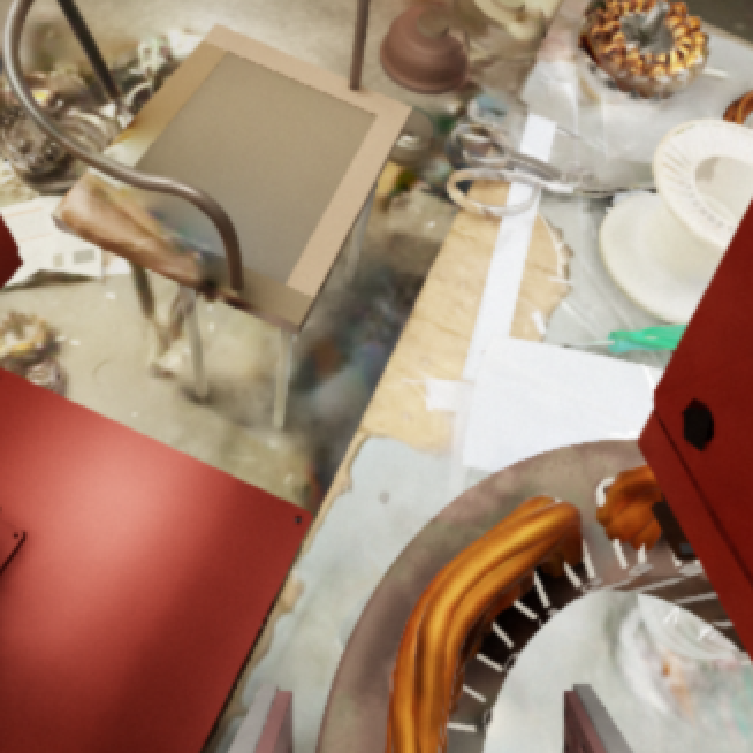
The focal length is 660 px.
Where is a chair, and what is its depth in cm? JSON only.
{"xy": [219, 164], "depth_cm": 97.7}
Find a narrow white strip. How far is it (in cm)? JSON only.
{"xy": [491, 300], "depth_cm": 52.7}
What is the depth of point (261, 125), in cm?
102.5
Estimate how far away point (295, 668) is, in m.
0.388
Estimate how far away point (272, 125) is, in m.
1.030
